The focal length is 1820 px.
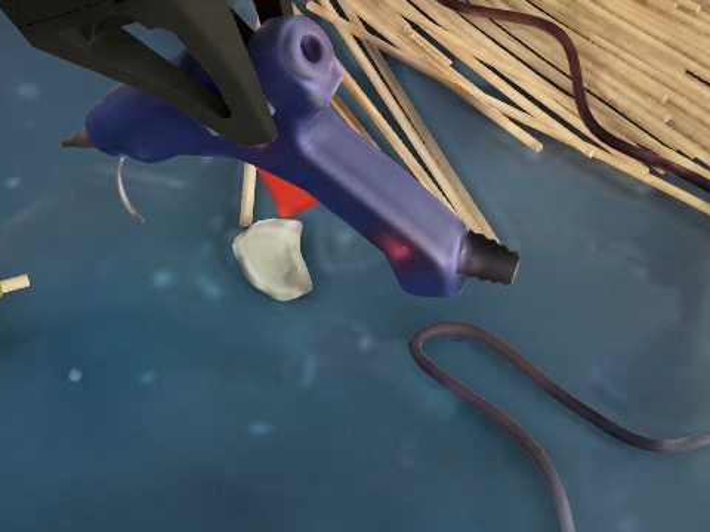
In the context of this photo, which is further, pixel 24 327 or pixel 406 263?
pixel 24 327

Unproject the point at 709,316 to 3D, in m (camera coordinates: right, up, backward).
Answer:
(0.128, -0.018, -0.661)

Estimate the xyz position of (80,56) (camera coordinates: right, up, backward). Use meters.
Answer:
(-0.082, 0.063, -0.543)

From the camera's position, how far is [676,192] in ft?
2.270

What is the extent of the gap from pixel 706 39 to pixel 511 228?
12.2 centimetres

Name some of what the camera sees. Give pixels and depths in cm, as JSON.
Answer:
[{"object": "hot glue gun", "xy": [423, 229], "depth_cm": 58.2}, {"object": "glue gun cord", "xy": [456, 6], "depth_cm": 74.3}, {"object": "long stick", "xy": [487, 228], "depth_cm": 68.1}]

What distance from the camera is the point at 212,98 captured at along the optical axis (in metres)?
0.559

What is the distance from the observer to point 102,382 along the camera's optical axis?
2.097 feet

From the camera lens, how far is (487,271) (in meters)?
0.587

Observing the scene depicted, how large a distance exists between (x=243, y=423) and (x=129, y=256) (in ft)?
0.286

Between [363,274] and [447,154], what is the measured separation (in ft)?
0.225

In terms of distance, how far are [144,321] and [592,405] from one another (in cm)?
16.3

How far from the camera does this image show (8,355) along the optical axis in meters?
0.646

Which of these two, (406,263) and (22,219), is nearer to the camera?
(406,263)

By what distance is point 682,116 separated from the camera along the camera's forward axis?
717mm

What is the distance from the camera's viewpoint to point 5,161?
705mm

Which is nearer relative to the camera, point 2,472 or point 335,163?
point 335,163

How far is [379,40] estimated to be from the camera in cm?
74.2
